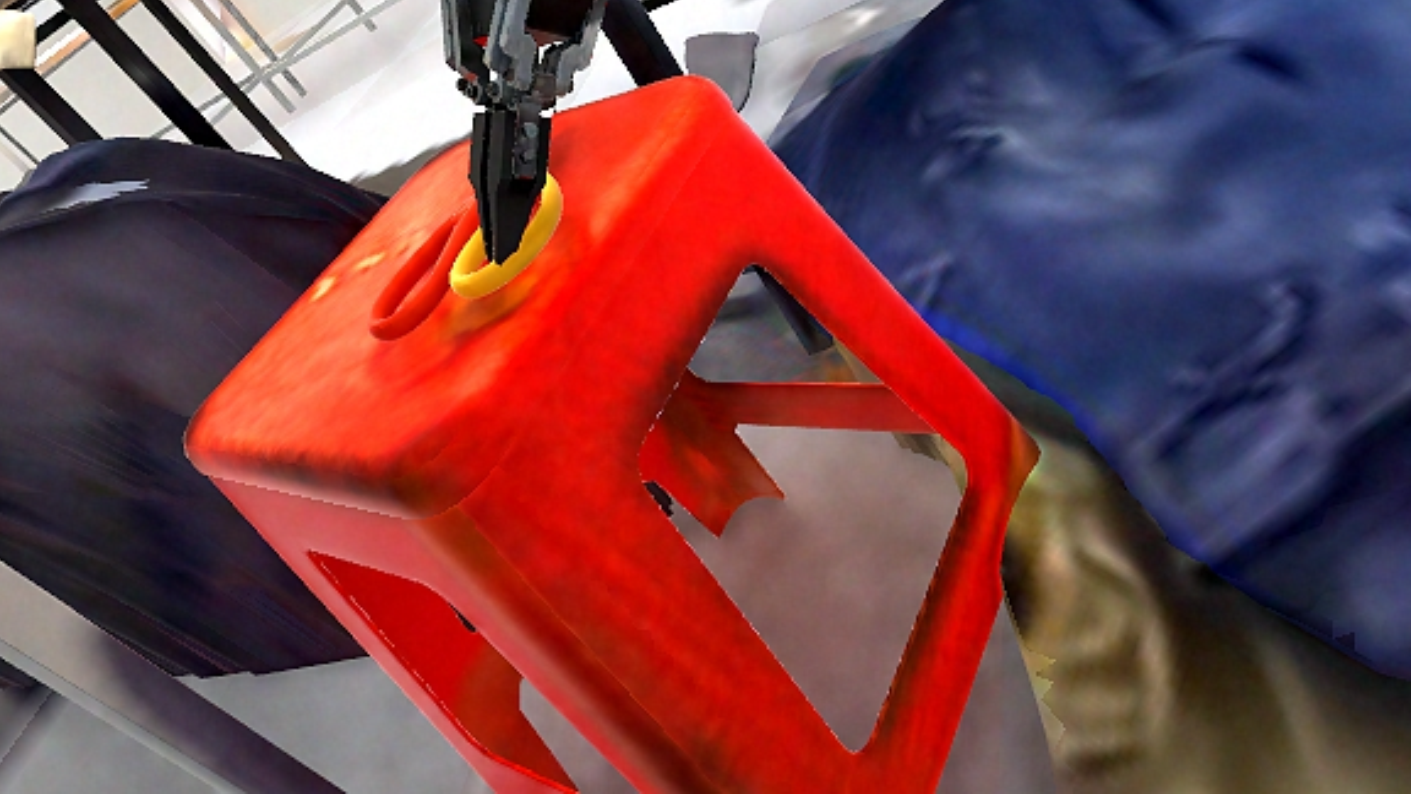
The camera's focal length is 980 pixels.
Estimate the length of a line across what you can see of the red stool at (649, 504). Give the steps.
True size ≈ 38.5 cm
Edges: (423, 712), (890, 284)
Size in the image = √((890 - 423)² + (712 - 284)²) = 633 px
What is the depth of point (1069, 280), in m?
0.705
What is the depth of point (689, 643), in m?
0.429
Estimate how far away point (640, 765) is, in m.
0.450
